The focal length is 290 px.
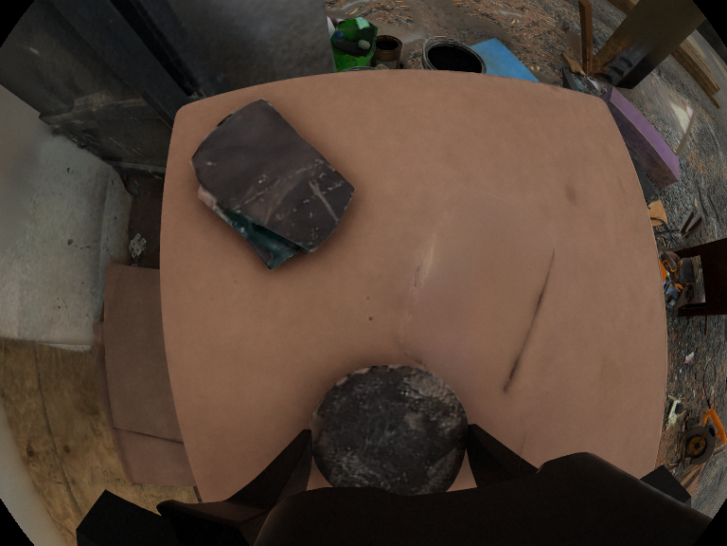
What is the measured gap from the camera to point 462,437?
0.121m

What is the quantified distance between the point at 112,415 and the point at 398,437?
77.0 centimetres

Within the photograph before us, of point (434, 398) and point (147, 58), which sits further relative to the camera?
point (147, 58)

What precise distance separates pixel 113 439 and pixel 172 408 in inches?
9.30

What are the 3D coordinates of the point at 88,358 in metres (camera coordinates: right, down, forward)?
(-0.645, 0.201, 0.455)

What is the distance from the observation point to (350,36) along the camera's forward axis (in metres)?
0.592

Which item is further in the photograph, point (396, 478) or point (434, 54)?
point (434, 54)

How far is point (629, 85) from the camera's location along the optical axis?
807 mm

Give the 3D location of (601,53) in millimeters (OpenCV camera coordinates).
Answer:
(972, -895, 675)

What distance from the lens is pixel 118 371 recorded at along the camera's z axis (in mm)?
494

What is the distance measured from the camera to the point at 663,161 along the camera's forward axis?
0.649 metres

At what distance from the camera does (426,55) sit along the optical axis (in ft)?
2.015

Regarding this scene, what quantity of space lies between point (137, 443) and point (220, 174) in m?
0.726

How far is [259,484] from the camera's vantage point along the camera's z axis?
3.14 inches

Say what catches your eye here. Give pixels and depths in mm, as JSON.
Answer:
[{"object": "dark grey slab", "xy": [280, 167], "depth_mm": 151}, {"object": "green container", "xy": [352, 38], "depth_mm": 595}]

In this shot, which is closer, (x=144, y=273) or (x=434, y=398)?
(x=434, y=398)

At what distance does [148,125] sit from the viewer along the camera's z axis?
15.12 inches

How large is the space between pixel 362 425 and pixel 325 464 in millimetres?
28
